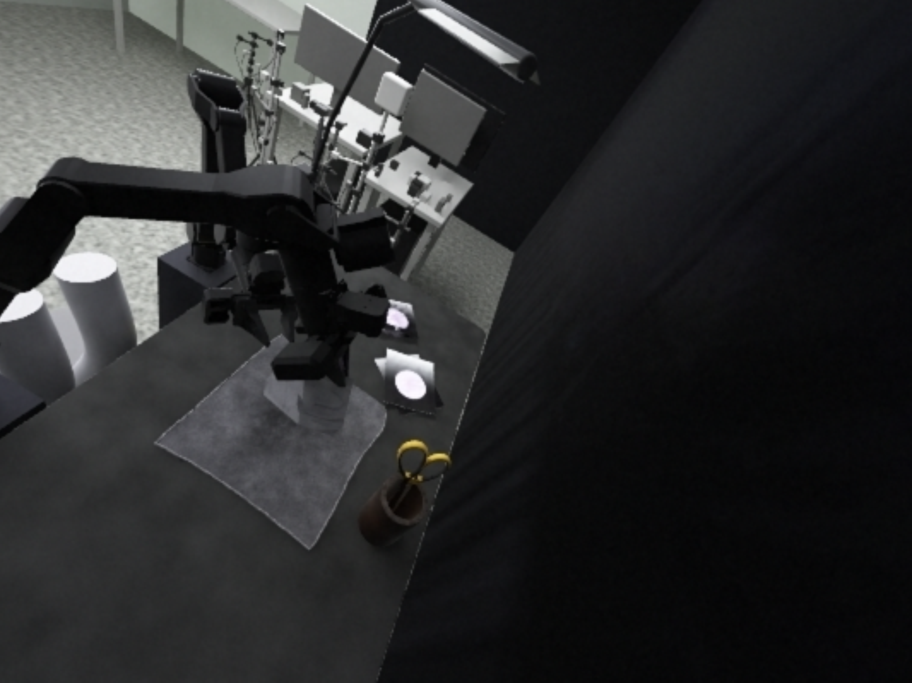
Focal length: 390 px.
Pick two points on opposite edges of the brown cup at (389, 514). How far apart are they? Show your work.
Physical span ≈ 13.4 cm
Opposite edges: (365, 539), (420, 483)
Span in pixels = √((420 - 365)² + (539 - 483)²) = 78 px
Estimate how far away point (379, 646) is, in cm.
57.3
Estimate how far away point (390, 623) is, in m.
0.60
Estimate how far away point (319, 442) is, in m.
0.74
